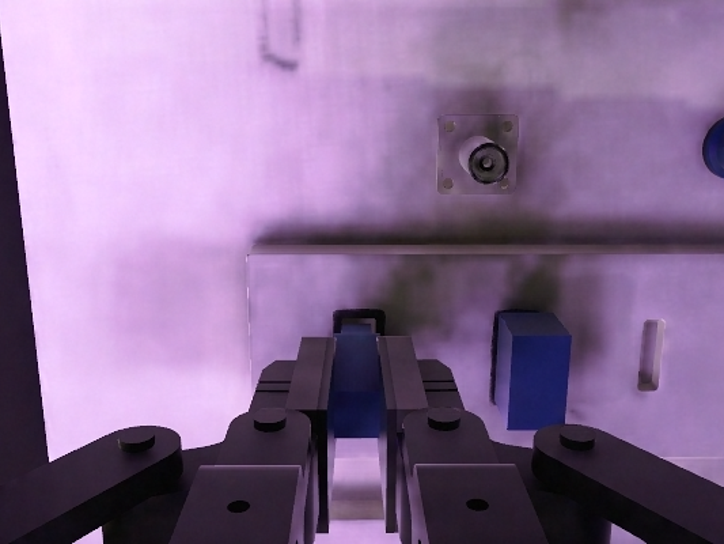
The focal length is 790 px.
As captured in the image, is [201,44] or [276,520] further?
[201,44]

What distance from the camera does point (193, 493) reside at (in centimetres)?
8.9

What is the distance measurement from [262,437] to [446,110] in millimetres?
90

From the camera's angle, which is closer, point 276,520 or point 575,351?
point 276,520

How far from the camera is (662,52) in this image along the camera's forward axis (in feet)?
0.557

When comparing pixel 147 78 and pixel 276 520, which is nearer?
pixel 276 520

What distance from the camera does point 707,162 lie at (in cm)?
17.4

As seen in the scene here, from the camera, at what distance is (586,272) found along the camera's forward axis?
0.173 metres

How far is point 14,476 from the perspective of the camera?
0.660 ft

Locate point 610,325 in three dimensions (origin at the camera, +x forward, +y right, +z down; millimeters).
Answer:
(177, 55, 12)

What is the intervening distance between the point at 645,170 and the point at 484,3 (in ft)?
0.169

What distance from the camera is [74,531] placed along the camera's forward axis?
9.5 centimetres

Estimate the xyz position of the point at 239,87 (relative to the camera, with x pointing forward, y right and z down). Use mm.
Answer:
(170, -26, -40)

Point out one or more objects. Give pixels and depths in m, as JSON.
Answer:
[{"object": "blue block", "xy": [519, 389], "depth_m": 0.163}]

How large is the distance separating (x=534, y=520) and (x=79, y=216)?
13.0 centimetres

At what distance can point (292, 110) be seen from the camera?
0.563 feet

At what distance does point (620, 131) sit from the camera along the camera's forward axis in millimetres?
174

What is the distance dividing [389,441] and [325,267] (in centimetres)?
5.6
